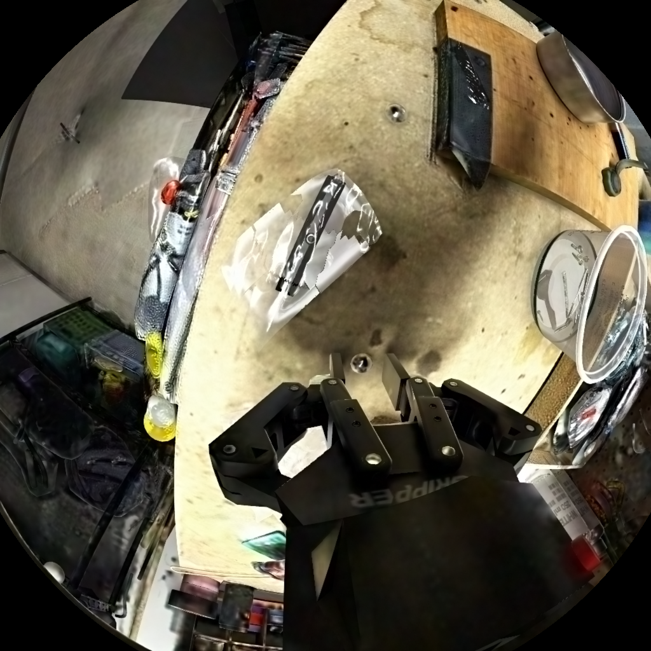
Question: Tell me the distance between the surface at (x=212, y=533) and the wooden board at (x=496, y=122). Give it in centimetres.
Answer: 55.5 cm

Question: Need depth of the clear plastic container at (x=571, y=313) from the camera. Give it in centimetres.
Answer: 10.9 cm

Question: distance from camera to the surface at (x=105, y=241) in centimetres?
Answer: 95.0 cm

